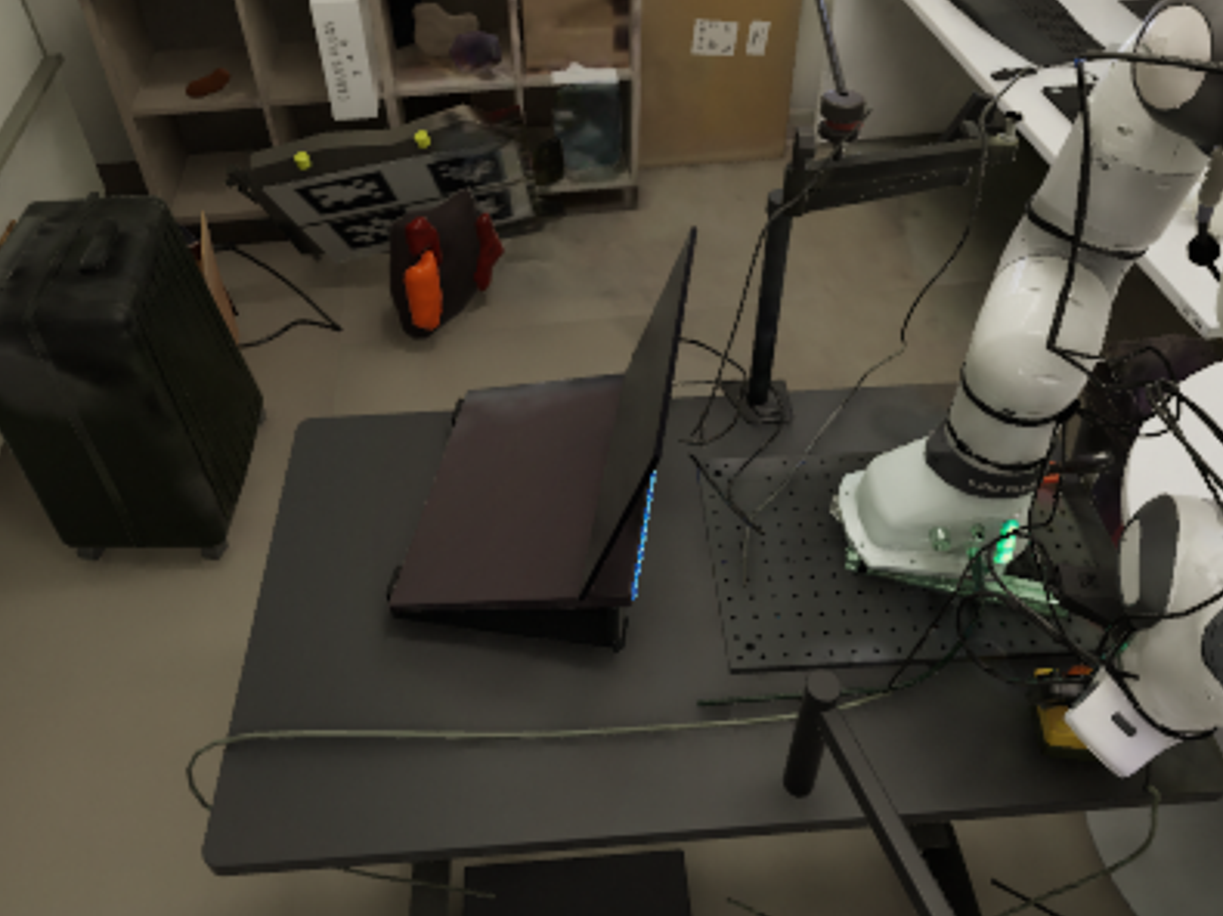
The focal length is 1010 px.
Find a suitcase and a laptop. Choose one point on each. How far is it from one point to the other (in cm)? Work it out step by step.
Suitcase: at (143, 372), depth ≈ 190.1 cm
Laptop: at (555, 512), depth ≈ 115.6 cm
Offset in the image plane ≈ 82.2 cm
Depth offset = 190.1 − 115.6 = 74.5 cm
Distance = √(offset in the image plane² + depth offset²) = √(82.2² + 74.5²) = 110.9 cm
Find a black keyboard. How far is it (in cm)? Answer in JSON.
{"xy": [1020, 26], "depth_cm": 241.7}
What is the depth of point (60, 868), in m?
1.74
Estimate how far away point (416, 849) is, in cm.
98.0
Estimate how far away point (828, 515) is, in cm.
126.4
